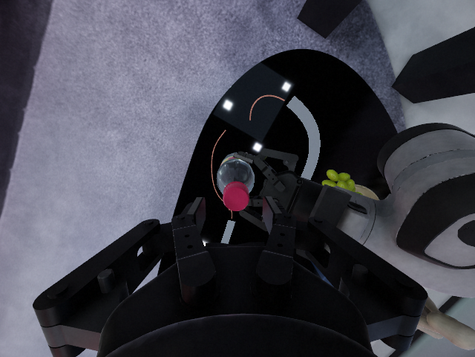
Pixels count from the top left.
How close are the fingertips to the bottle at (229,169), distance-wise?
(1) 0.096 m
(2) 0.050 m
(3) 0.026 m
1
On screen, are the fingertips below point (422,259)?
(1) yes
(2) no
2
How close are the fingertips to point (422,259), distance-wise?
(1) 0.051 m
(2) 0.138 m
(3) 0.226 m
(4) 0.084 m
3
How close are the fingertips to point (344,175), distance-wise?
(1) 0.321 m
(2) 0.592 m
1
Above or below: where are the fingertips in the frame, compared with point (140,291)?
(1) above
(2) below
1
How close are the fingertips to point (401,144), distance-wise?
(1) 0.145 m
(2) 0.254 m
2
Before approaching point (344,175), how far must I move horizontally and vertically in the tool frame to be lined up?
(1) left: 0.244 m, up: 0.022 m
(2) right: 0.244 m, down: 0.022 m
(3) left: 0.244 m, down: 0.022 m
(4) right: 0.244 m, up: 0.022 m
2
